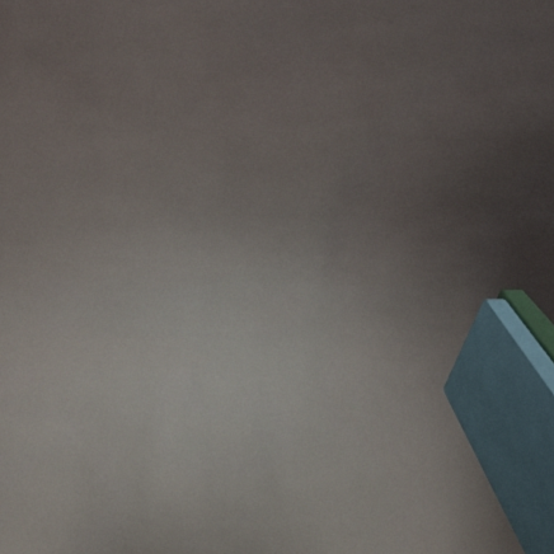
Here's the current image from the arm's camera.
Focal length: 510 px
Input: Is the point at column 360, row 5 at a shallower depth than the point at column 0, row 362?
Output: nope
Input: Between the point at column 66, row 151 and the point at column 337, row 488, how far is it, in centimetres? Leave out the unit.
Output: 39.3
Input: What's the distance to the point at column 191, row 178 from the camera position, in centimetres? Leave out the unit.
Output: 48.1
